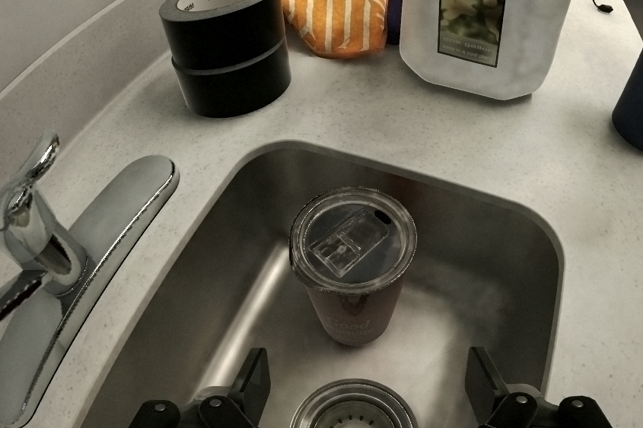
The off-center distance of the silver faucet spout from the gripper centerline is 0.202 m left.
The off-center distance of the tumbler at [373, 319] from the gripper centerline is 0.006 m right.
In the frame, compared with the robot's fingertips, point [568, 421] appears lower.
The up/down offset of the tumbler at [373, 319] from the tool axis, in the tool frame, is 0.045 m down.
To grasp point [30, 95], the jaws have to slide left.
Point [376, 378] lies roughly 0.207 m from the fingertips.
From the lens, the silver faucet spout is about 0.208 m away.
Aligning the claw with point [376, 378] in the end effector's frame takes 0.010 m right and 0.125 m down.
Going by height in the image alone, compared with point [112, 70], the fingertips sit lower.
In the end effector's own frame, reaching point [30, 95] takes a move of 0.314 m left, 0.157 m up and 0.132 m forward.
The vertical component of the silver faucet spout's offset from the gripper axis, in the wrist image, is 0.019 m up.
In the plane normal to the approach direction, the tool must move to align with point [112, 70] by 0.279 m left and 0.186 m up.
